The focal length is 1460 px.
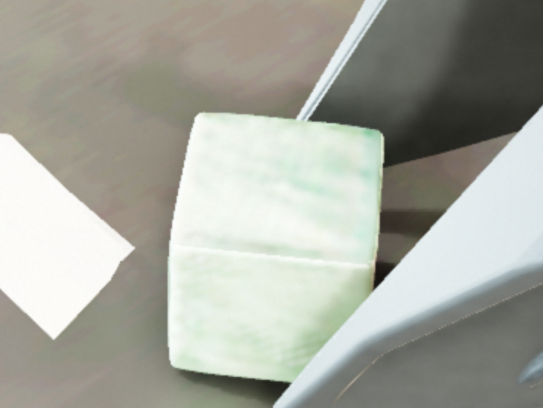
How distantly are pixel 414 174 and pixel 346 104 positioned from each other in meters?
0.031

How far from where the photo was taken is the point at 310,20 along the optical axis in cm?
29.1

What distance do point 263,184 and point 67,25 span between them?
87 mm

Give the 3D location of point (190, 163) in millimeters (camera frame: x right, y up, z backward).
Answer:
(-12, 6, -218)

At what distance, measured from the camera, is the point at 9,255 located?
0.799 feet

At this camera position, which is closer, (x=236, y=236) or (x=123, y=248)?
(x=236, y=236)

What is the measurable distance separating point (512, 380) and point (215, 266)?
45mm

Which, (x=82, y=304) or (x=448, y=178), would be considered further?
(x=448, y=178)

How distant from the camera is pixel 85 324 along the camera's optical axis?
23.4 cm

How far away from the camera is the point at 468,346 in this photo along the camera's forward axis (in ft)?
0.613

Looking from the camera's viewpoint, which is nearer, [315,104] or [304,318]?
[304,318]

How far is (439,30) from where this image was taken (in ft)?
0.740

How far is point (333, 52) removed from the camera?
0.284 meters

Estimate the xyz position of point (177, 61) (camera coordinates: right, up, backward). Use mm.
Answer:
(-18, 27, -280)

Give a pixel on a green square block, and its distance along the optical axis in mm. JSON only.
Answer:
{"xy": [261, 298], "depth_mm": 213}

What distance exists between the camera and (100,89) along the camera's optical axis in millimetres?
274

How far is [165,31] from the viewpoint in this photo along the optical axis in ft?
0.940

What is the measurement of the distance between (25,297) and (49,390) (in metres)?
0.019
